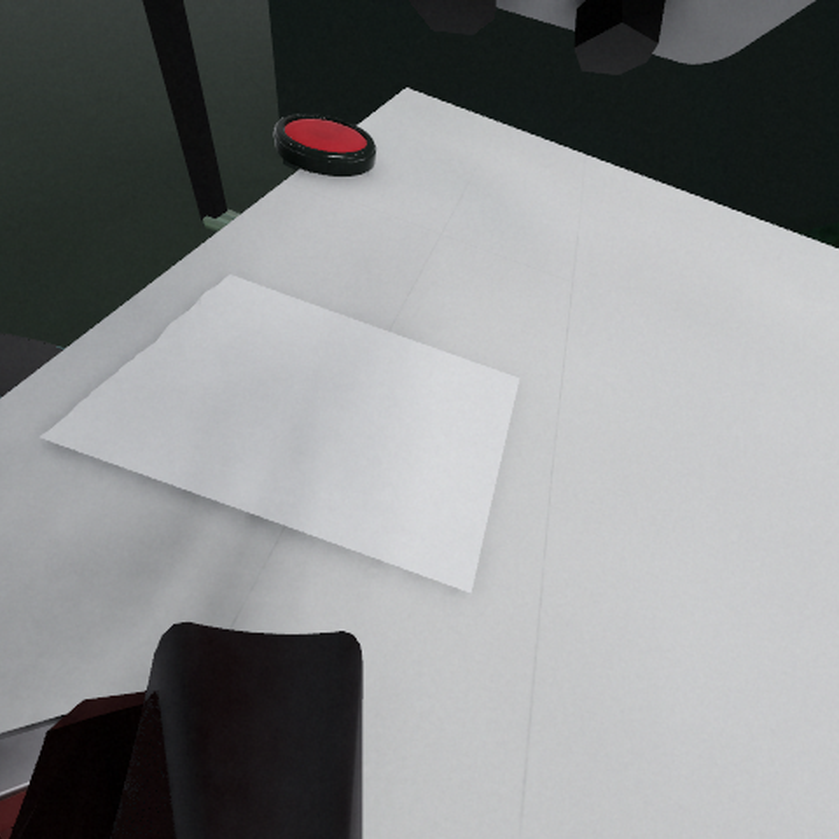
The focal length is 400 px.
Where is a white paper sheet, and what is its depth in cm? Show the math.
Location: (310, 373)
Edges: (136, 356), (494, 485)
Apparent span = √((494 - 136)² + (485 - 356)²) = 381 px
Physical span ≈ 14.7 cm
Depth = focal length × physical span / apparent span = 400 × 14.7 / 381 = 15.4 cm
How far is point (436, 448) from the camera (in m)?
0.16
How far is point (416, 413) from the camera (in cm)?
17.0
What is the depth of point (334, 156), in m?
0.26
